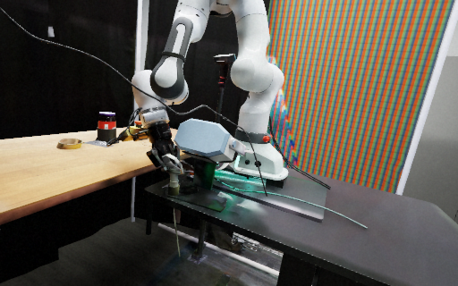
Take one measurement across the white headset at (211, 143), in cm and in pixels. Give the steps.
Physical size ≈ 19.4 cm
Edges: (179, 124), (236, 158)
Size in pixels = sqrt((236 - 179)^2 + (158 - 124)^2) = 66 px
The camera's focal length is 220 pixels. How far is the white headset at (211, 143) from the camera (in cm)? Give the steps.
Distance = focal length * physical size / size in pixels = 220 * 19.4 / 66 = 64.7 cm
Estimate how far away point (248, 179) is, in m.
0.776
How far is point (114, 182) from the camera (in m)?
0.702
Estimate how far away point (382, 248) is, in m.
0.536
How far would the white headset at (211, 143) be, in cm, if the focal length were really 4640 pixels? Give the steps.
Distance = focal length * physical size / size in pixels = 4640 * 19.4 / 66 = 1363.9 cm
